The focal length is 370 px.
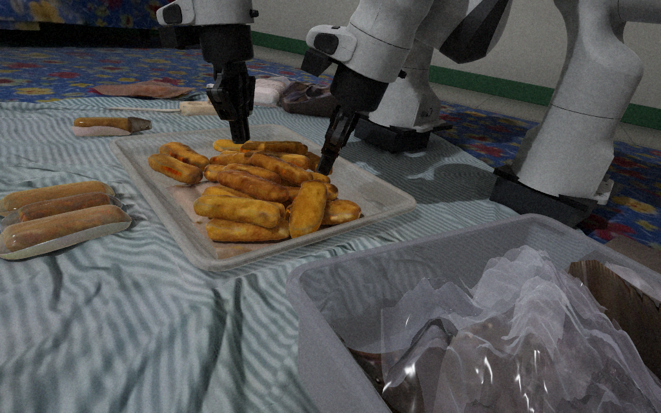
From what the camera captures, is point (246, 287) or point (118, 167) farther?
point (118, 167)

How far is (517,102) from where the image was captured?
191.6 cm

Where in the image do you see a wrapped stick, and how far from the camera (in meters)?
(47, 228), 0.423 meters

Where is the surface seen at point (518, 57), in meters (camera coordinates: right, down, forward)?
(0.995, -0.787, 1.935)

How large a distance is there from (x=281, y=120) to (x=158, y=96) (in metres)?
0.379

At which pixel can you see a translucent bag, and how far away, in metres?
[601,331], 0.316 metres

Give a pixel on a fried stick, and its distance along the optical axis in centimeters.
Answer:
(210,205), 48.4 centimeters

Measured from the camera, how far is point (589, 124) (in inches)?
23.28

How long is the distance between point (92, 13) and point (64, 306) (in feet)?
5.819

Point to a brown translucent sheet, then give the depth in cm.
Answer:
[147,88], 102.5 cm

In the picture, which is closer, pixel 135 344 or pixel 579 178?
pixel 135 344

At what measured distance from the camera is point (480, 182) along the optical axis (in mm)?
817

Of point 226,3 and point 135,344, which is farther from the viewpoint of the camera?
point 226,3

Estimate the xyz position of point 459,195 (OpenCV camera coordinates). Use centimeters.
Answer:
(26.0, -2.3, 73.9)

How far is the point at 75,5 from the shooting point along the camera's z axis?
156.9cm

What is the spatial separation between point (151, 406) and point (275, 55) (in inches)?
92.00

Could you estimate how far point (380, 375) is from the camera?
1.084 feet

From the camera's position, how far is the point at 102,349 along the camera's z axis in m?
0.321

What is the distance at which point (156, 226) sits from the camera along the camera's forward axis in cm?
48.6

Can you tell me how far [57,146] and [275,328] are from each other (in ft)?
2.007

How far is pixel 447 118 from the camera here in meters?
1.366
